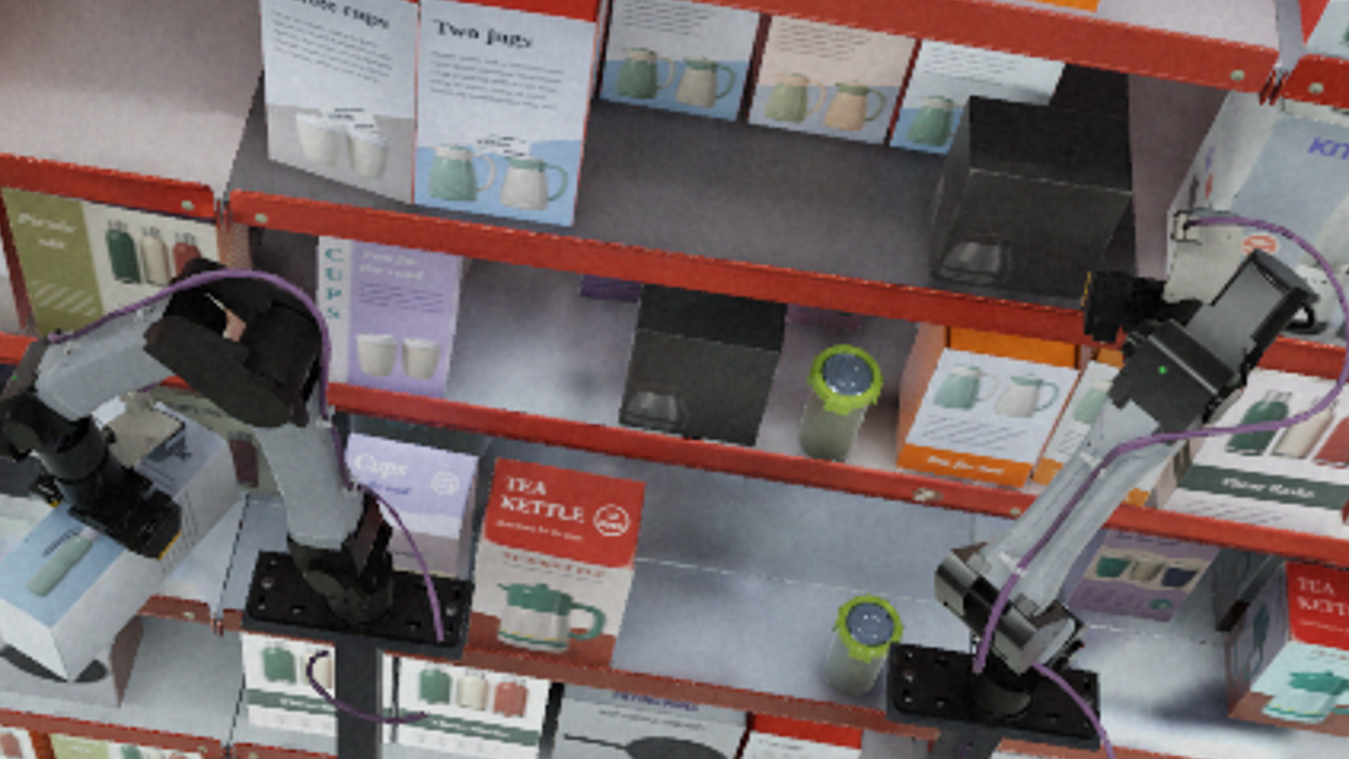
Along the viewing direction, how far away is the green rimmed container at (846, 400)? 2.02 m
How wide is the black box at (996, 231) from the gripper's point of view? 0.18 m
